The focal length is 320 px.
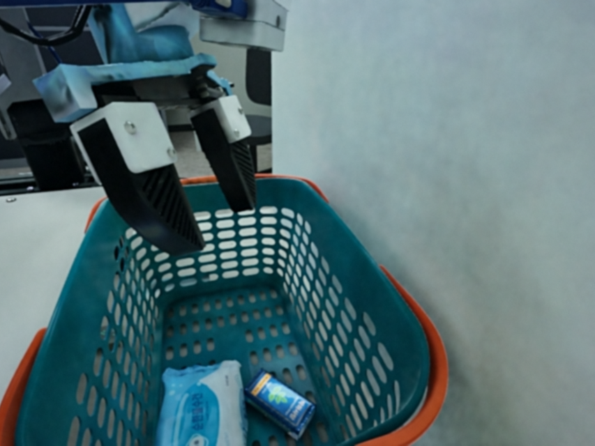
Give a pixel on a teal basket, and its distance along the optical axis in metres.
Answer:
(66, 352), 0.217 metres

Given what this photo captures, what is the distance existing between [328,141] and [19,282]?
15.28 inches

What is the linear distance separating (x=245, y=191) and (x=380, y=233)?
14.2 cm

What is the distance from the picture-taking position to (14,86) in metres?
0.44

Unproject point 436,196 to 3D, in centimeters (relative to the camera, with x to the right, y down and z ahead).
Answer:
(10.1, -2.0, 24.1)

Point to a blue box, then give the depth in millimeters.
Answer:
(291, 403), 358 millimeters

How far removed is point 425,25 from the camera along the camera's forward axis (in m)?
0.23

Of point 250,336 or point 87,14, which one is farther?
point 250,336

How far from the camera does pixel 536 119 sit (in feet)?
0.55

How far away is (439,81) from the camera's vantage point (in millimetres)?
223

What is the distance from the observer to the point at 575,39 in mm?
146

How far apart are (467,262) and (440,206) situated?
0.141 ft

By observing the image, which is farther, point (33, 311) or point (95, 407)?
point (33, 311)

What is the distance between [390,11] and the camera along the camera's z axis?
262mm

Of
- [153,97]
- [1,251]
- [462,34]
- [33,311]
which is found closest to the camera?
[462,34]

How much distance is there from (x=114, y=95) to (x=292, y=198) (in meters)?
0.31

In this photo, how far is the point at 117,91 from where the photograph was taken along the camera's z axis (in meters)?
0.18

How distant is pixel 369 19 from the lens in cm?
29.1

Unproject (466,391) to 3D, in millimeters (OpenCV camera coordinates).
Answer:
(122, 123, 239)
